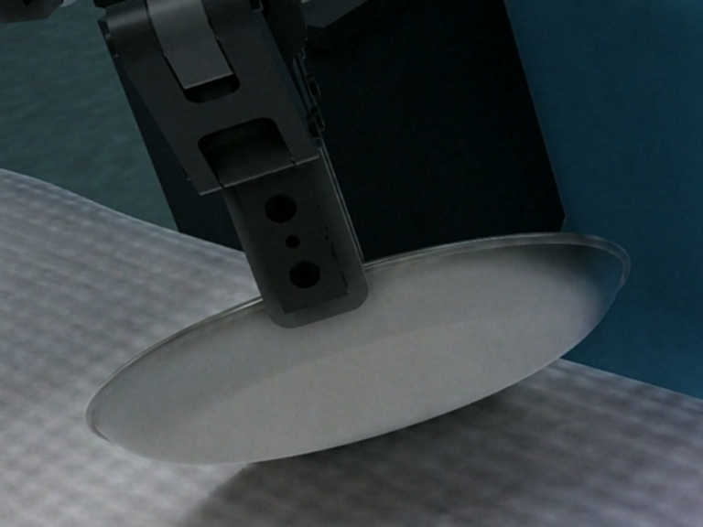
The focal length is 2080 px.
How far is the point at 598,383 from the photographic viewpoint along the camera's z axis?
550mm

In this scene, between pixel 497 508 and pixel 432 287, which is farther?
pixel 497 508

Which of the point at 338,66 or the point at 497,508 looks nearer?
the point at 497,508

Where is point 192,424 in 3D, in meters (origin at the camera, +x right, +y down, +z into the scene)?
(-0.037, 0.037, 0.481)

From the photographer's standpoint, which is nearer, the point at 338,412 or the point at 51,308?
the point at 338,412

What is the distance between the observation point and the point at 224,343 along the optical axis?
17.69 inches

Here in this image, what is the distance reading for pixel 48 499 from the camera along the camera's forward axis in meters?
0.582

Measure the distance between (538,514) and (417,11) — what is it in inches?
15.16

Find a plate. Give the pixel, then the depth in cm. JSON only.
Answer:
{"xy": [281, 387], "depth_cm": 47.1}

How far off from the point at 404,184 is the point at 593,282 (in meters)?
0.391

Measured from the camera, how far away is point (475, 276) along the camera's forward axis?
45.1cm

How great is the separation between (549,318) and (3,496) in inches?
7.43

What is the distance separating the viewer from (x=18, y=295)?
0.700 metres

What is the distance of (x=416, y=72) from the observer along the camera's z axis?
2.826 feet

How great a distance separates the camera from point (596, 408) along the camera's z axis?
540 millimetres

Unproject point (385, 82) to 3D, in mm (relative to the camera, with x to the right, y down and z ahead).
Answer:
(14, -74, 852)

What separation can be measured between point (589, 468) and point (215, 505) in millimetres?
103

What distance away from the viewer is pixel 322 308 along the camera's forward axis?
0.438 meters
